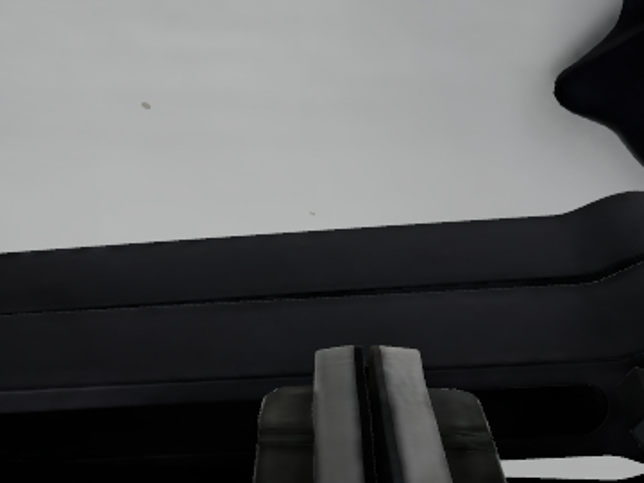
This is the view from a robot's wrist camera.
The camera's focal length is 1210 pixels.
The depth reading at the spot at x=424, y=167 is 41 centimeters.
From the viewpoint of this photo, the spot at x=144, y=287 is 21 centimeters away.
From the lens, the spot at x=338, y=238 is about 22 centimeters away.
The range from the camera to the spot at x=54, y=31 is 38 centimeters.
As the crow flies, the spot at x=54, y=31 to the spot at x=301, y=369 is 23 centimeters.
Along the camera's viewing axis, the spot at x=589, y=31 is 38 centimeters out.
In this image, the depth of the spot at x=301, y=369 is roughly 19 centimeters.
